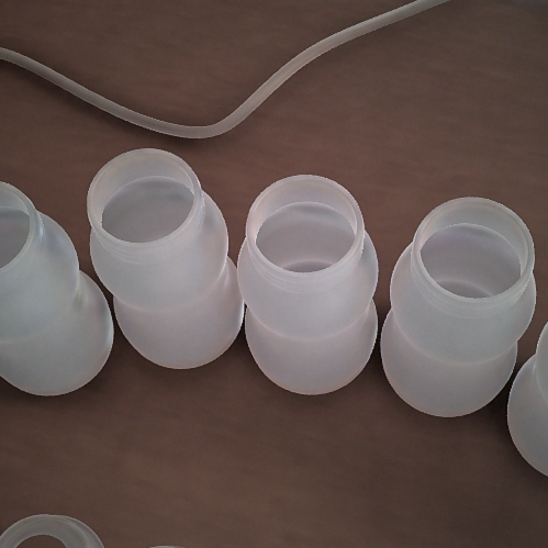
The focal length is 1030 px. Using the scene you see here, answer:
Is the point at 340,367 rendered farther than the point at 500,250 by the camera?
Yes

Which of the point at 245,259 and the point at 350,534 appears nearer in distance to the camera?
the point at 245,259

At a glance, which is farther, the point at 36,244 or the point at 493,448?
the point at 493,448

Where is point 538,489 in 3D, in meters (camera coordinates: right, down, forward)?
(0.101, 0.083, 0.396)

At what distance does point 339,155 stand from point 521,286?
0.162 metres

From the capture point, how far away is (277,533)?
39.5 cm

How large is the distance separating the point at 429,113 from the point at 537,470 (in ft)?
0.550

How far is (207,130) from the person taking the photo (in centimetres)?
45.8

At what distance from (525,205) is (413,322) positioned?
0.130m

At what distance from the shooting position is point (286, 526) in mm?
395

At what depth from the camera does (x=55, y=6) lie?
20.01 inches

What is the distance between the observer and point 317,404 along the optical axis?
1.362ft

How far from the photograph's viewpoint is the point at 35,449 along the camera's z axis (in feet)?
1.358

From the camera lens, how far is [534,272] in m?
0.434

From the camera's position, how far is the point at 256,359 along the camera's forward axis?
40.3cm

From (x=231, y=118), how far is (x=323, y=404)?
5.06 inches

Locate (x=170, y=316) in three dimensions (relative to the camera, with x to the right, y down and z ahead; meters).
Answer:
(-0.038, 0.016, 0.375)
